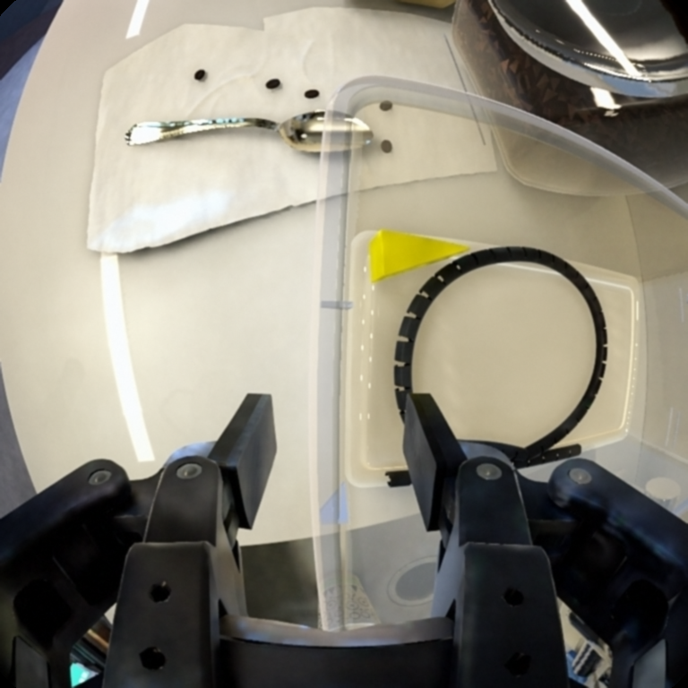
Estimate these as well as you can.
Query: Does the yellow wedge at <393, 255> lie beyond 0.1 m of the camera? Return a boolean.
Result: true
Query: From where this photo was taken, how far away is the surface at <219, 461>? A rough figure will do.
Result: It's 6 cm away.
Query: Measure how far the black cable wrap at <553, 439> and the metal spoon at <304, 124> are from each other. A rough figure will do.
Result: About 28 cm, straight-line.
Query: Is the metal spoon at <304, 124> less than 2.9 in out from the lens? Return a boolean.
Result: false
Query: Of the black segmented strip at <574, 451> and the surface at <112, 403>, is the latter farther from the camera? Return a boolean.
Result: false
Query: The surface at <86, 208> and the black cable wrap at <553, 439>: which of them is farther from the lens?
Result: It's the black cable wrap at <553, 439>.
